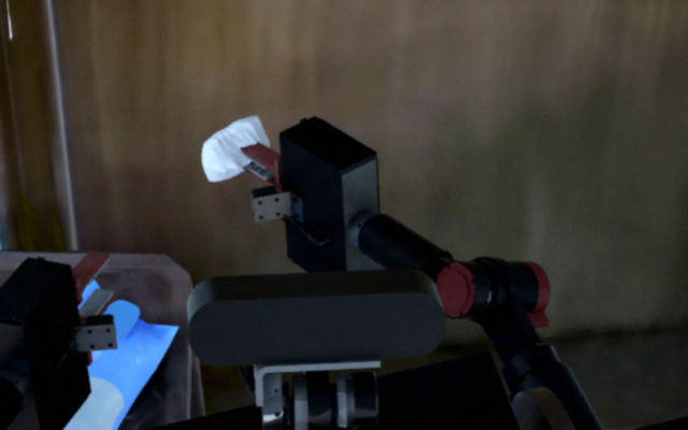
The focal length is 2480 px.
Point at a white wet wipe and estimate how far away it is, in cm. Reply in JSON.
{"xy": [225, 145], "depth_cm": 232.6}
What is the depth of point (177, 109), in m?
2.65
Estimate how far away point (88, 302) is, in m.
2.24
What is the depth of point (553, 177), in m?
2.83
